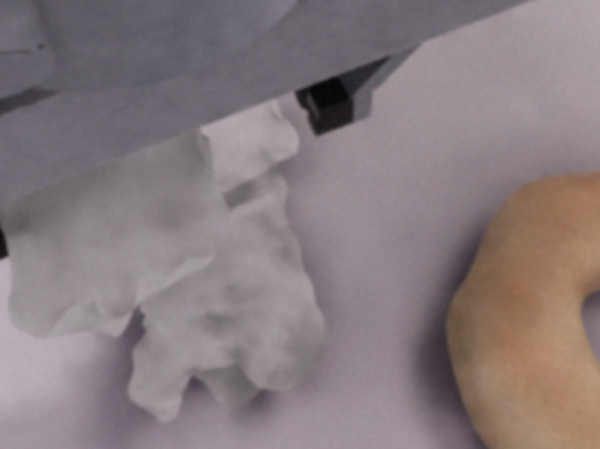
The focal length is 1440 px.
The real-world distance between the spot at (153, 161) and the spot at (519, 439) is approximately 122 millimeters.
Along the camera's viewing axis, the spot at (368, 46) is 308 millimeters out.
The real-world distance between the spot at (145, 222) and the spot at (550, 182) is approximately 130 millimeters.
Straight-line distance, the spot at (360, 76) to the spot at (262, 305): 87 millimeters.
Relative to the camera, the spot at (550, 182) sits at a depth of 415 millimeters.
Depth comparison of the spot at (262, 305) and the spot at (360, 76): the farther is the spot at (262, 305).
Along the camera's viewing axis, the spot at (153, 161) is 351 millimeters out.
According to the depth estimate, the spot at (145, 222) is 344 millimeters from the camera.
